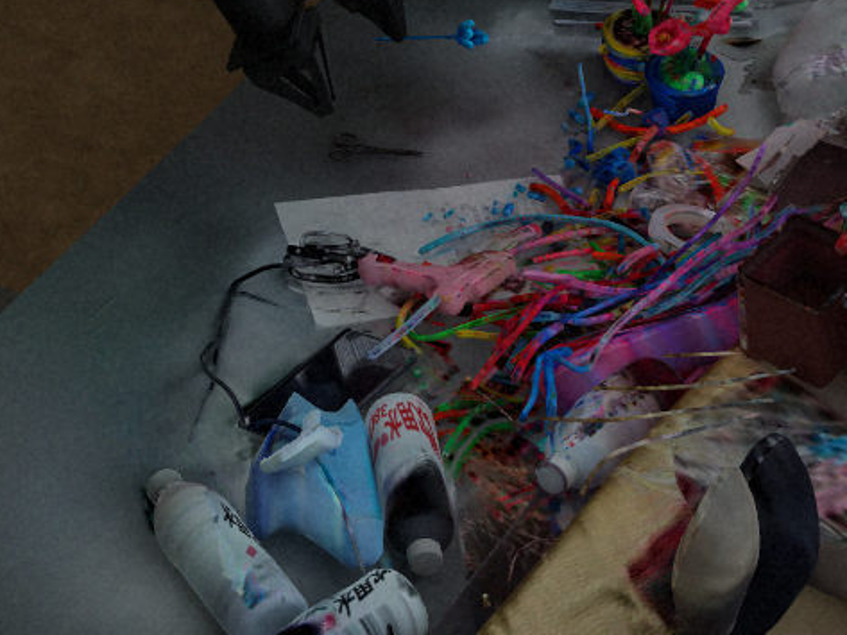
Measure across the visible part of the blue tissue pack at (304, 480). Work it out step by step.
True size: about 10.1 cm
Edge pixels: (247, 480), (377, 480)
Size in the image = 377 - 247 = 130 px
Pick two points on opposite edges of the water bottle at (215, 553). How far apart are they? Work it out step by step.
True size: about 6.0 cm
Edge pixels: (185, 577), (248, 528)
Size in the image = sqrt((248 - 185)^2 + (577 - 528)^2) = 80 px
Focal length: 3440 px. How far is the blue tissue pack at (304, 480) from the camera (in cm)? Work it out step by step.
Distance = focal length * true size / size in the image = 3440 * 10.1 / 130 = 267.3 cm
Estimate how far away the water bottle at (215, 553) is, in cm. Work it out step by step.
Distance = focal length * true size / size in the image = 3440 * 6.0 / 80 = 258.0 cm
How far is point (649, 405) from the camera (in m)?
2.727
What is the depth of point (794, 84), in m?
3.112
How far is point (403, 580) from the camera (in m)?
2.536
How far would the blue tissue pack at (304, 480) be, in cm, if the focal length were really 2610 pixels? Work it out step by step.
Distance = focal length * true size / size in the image = 2610 * 10.1 / 130 = 202.8 cm
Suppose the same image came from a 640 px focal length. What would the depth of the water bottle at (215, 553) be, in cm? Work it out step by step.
Distance = focal length * true size / size in the image = 640 * 6.0 / 80 = 48.0 cm
